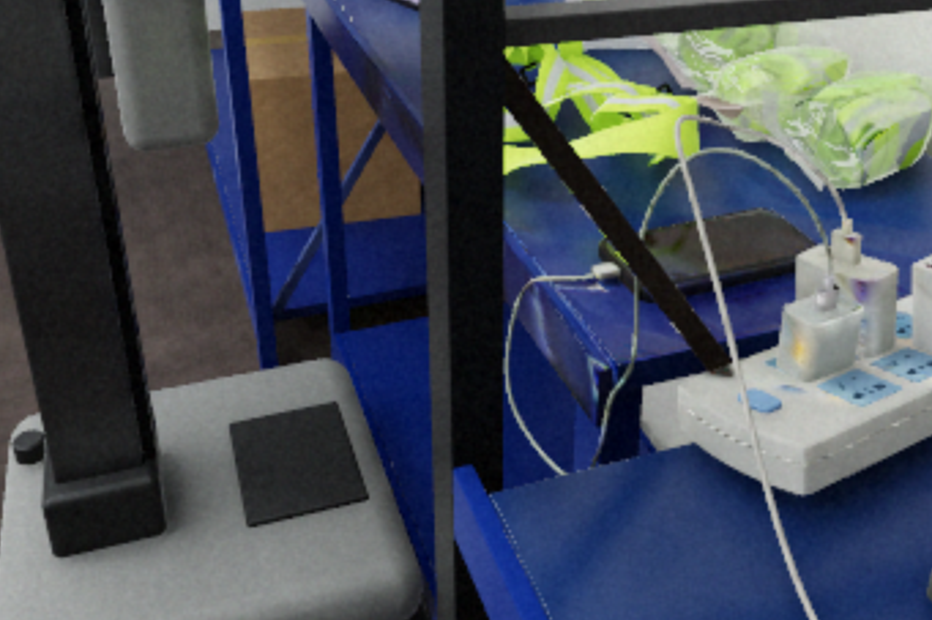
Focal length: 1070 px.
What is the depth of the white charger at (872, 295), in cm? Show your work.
Actual size ≈ 8.1 cm
Endpoints: (848, 219), (889, 349)
Apparent size = √((889 − 848)² + (349 − 219)²) = 136 px
Distance from the camera = focal length × actual size ÷ apparent size = 1070 × 8.1 ÷ 136 = 63.7 cm
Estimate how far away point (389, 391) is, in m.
1.698
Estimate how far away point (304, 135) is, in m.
2.097
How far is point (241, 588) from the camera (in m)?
1.206
